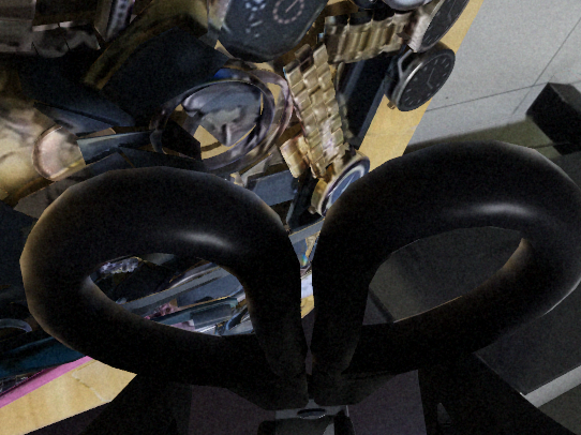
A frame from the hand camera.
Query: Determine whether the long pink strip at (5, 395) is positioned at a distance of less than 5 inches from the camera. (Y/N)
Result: N
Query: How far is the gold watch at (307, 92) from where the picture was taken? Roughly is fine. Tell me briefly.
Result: The camera is 9 inches from the gold watch at (307, 92).
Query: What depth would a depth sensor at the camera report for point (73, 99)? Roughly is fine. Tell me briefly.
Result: Roughly 7 inches from the viewpoint.
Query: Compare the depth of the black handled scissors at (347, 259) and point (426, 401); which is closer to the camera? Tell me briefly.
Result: The black handled scissors at (347, 259) is nearer the lens.
